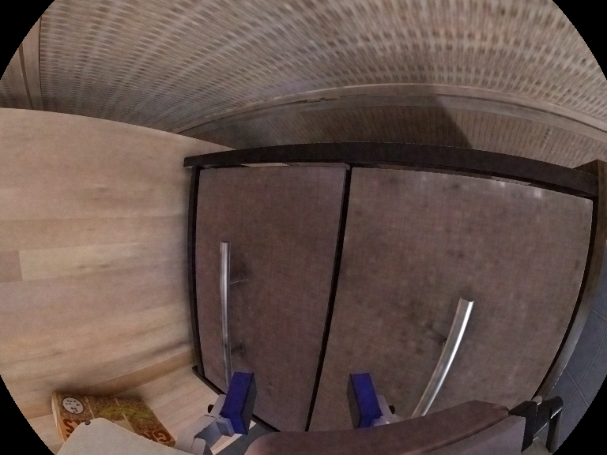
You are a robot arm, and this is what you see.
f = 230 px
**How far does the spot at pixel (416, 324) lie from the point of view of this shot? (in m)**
0.146

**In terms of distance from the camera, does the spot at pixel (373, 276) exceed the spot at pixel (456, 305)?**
Yes.

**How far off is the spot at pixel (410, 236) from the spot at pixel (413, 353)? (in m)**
0.090

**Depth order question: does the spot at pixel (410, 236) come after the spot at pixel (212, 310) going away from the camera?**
No.

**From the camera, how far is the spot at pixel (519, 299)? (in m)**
0.103

